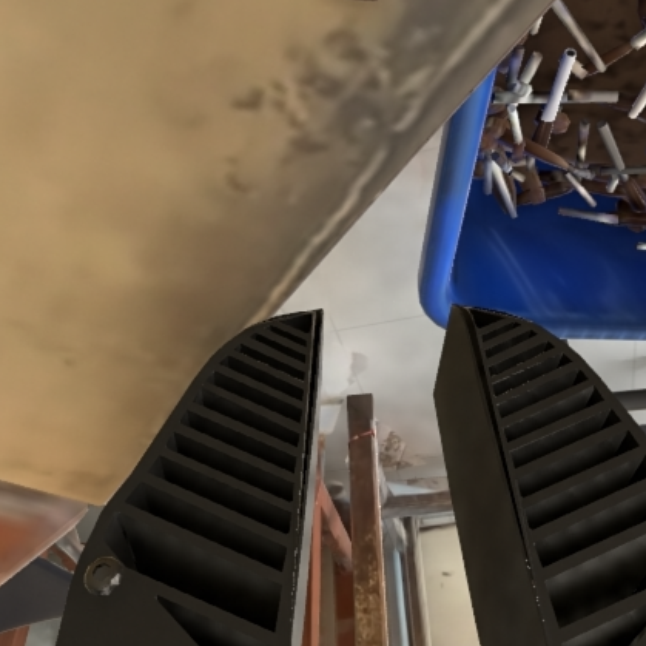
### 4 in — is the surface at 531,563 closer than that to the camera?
yes

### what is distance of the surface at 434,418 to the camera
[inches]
roughly 71.6 in

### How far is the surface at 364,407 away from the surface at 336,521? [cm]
roughly 35.1 cm

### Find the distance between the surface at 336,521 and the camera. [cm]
roughly 188.3 cm

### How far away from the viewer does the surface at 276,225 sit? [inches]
roughly 5.8 in

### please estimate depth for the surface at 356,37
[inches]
roughly 4.6 in

